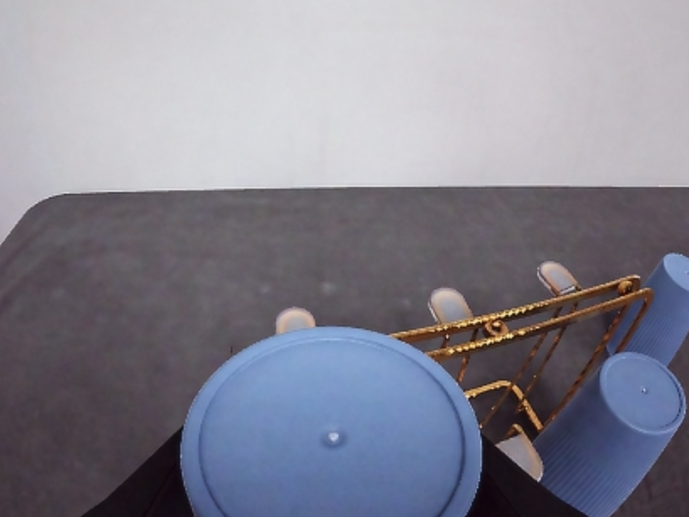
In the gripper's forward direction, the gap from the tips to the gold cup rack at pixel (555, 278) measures 12.7 centimeters.
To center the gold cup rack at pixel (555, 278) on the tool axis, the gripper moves 14.7 centimeters right and 2.1 centimeters down.
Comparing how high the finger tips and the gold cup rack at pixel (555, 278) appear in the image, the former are lower.
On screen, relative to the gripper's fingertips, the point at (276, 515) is lower.
